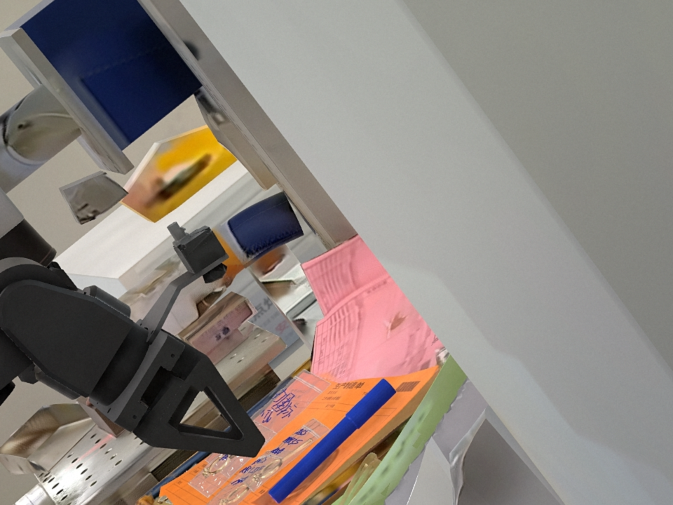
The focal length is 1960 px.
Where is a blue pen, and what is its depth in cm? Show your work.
Position in the image: (322, 447)
Edge pixels: (272, 498), (390, 384)
Span in the image = sqrt((390 - 272)**2 + (498 - 384)**2) = 164 px
True span ~ 11.0 cm
Depth = focal length * true span / span in the image = 1960 * 11.0 / 164 = 131.5 cm
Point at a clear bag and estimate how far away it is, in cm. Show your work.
Position in the image: (280, 414)
Edge pixels: (262, 427), (317, 376)
Span in the image = sqrt((317 - 262)**2 + (427 - 376)**2) = 75 px
True span ~ 5.7 cm
Depth = focal length * true span / span in the image = 1960 * 5.7 / 75 = 149.0 cm
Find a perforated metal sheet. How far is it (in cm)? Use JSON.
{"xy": [53, 438], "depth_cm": 173.3}
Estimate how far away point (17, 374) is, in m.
1.227
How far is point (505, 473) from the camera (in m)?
1.093
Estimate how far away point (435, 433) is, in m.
1.200
